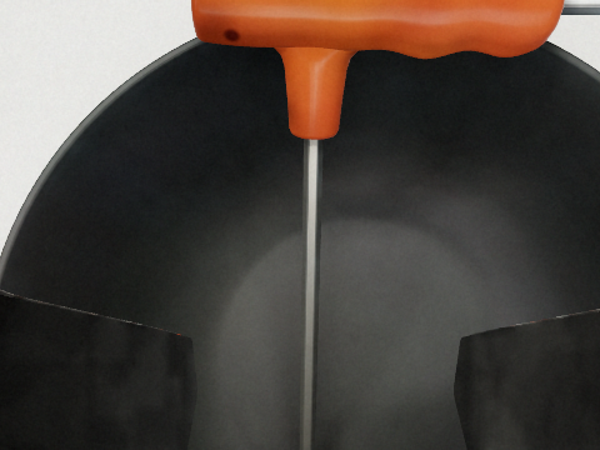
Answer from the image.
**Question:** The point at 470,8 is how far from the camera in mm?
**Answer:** 136

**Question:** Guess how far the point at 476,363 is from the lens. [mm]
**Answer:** 98

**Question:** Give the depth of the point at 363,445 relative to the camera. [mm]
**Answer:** 214

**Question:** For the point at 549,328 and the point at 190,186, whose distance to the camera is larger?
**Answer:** point at 190,186

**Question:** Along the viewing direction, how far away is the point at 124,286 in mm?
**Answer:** 201

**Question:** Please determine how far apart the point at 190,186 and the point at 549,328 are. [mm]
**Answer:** 145

